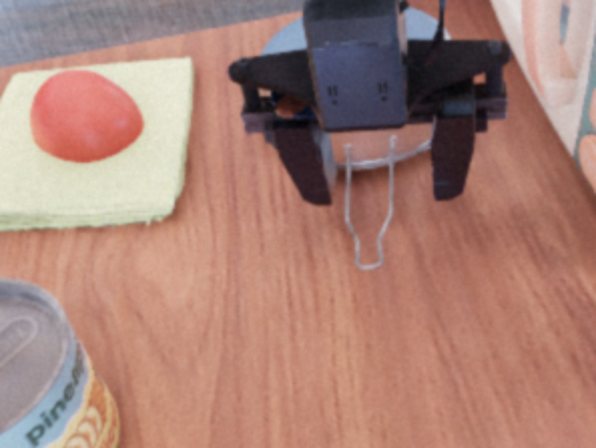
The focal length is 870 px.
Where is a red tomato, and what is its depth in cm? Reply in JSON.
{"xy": [101, 127], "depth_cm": 39.6}
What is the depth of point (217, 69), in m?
0.451
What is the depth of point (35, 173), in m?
0.402
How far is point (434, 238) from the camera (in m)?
0.357
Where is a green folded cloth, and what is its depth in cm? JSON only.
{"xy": [145, 191], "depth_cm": 38.5}
